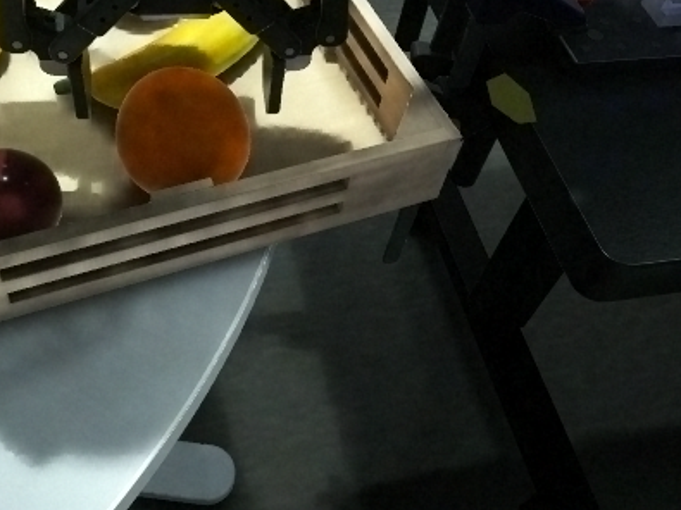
What's the depth of the orange fruit toy at [178, 104] in this frame? In centimetres, please. Round it. Number only. 36
What distance separates the point at [526, 66] from the camera? In centimetres, please. Round it. Number only. 51
Which is the more distant of the point at [99, 419] and the point at [628, 374]? point at [628, 374]
